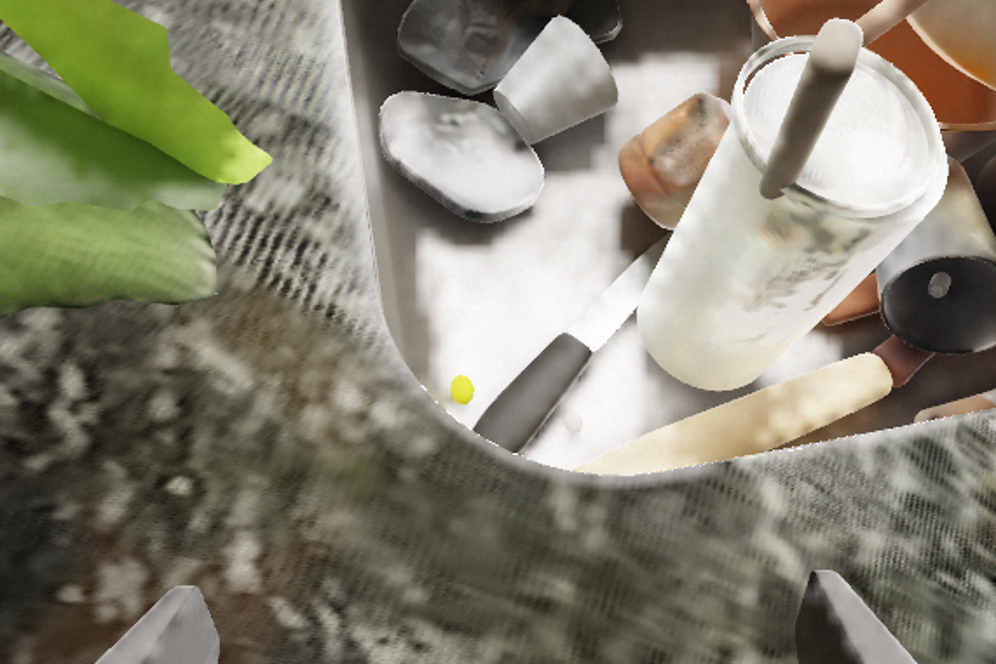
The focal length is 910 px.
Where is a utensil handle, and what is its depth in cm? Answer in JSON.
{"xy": [834, 47], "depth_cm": 19.3}
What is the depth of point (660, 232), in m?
0.42
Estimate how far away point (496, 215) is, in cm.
40.5
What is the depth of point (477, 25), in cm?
43.7
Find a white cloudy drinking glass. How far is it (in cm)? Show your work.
Location: (754, 293)
Opposite edges: (699, 182), (880, 262)
Span in the image = √((880 − 699)² + (262 − 182)²) = 198 px
True span ≈ 6.4 cm
Distance = focal length × true span ÷ span in the image = 910 × 6.4 ÷ 198 = 29.4 cm
